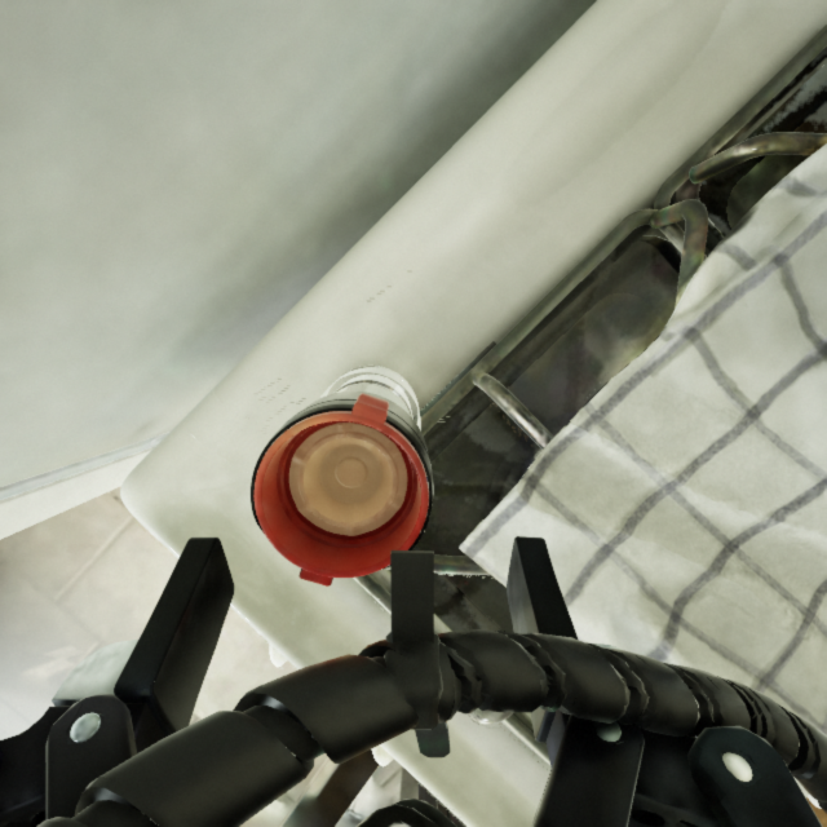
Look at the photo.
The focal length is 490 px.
Prompt: How far do the fingertips need to slide left or right to match up with the grate at <672, 230> in centimetres? Digits only. Positive means right.
Response: 12.3

Prompt: I need to know whether the surface at <107, 318> is less than 5.8 centimetres from the hand's fingertips.
Response: no

Prompt: Looking at this frame, how far are the fingertips from the spice jar in centimetres? Digits only.
Response: 2.4

Prompt: How far is the fingertip position from the surface at <741, 51> in centimetres? Digits only.
Response: 25.0

